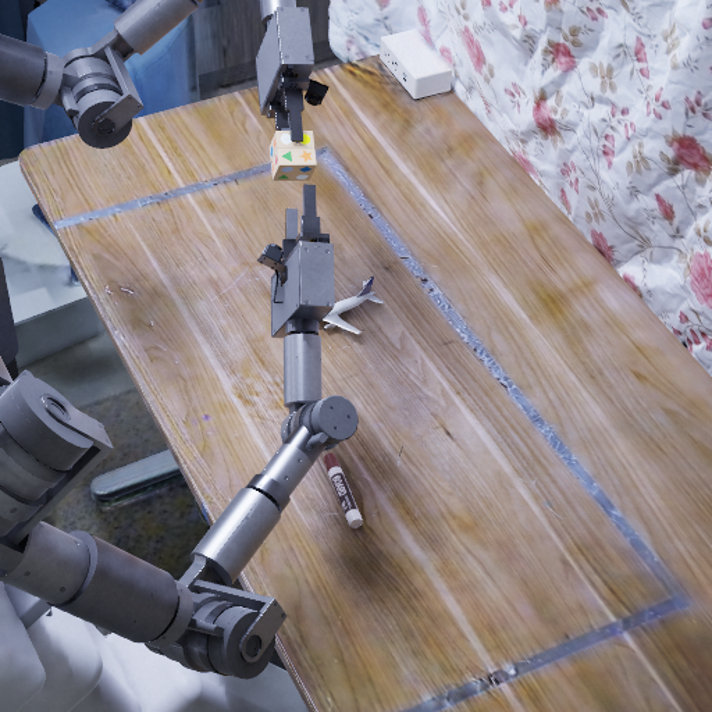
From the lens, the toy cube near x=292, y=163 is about 7.1 ft away.
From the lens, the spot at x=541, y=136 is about 8.5 ft away.
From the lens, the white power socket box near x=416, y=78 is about 9.3 ft away.
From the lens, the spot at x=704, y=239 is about 7.6 ft away.
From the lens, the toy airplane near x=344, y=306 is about 8.1 ft away.
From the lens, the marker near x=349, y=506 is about 7.2 ft away.
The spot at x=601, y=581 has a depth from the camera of 6.9 ft.
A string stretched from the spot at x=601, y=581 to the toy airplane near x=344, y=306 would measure 1.9 ft.
